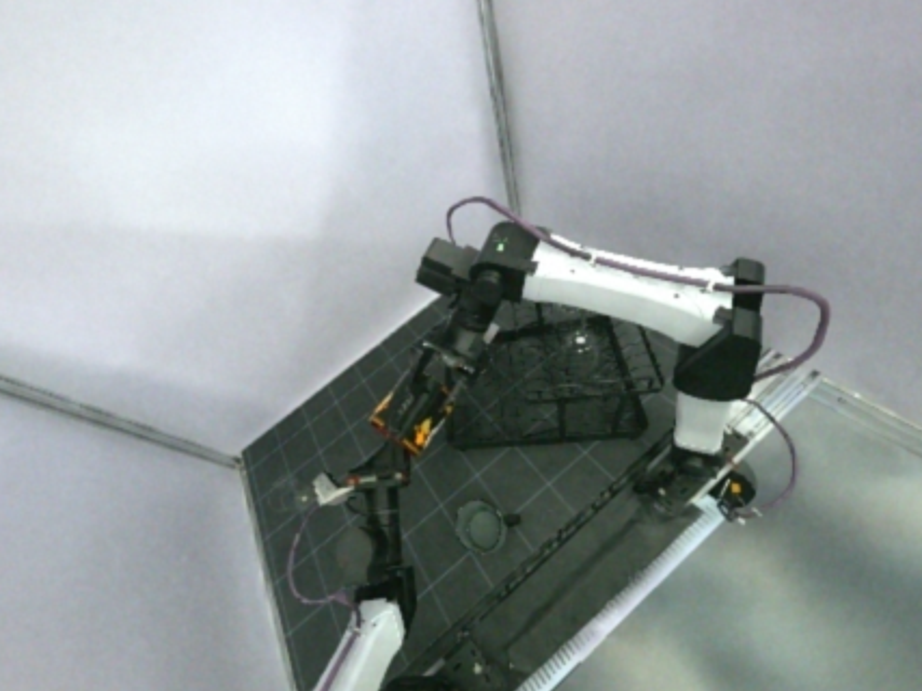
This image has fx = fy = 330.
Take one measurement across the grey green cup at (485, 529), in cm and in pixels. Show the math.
Real size: about 9.9 cm
Edges: (455, 517), (504, 537)
Size in the image = sqrt((504 - 455)^2 + (537 - 517)^2) = 53 px
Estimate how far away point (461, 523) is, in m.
0.664
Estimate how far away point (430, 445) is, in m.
0.832
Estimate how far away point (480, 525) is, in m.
0.690
